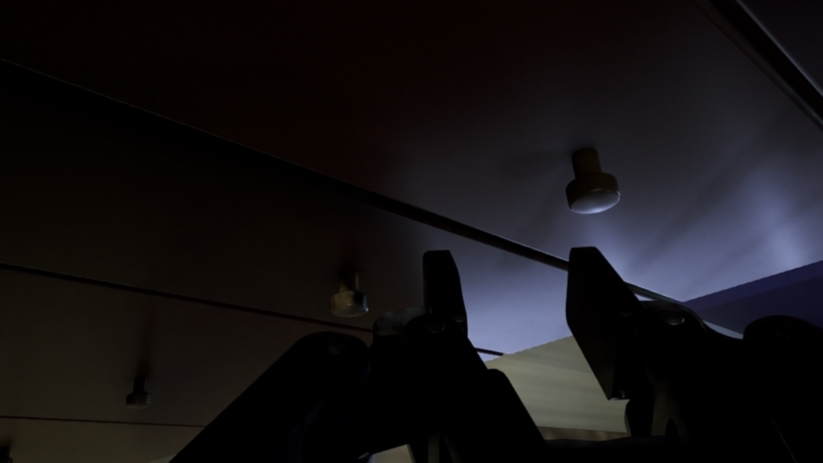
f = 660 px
[request] How far should you strafe to line up with pixel [768, 160]? Answer in centimeters.
[reply] 9.2 to the right
[request] Sideways, where's pixel [354, 140] compared to the fingertips? Answer in centimeters.
[reply] 4.0 to the left
[request] Based on this wrist cam shot, is pixel [204, 108] left of where the TCP is now?
[reply] Yep
[request] how far forward must the claw go to be level with pixel [768, 160]
Answer in centimeters. Digits only.
[reply] 4.7
[request] Does pointing the jaws straight at pixel [204, 108] require an upward or a downward shift in the gripper camera image?
[reply] up
[request] From the tips of the fingers, how far forward along the approach axis is pixel [354, 140]? Answer in centimeters. Digits only.
[reply] 2.7
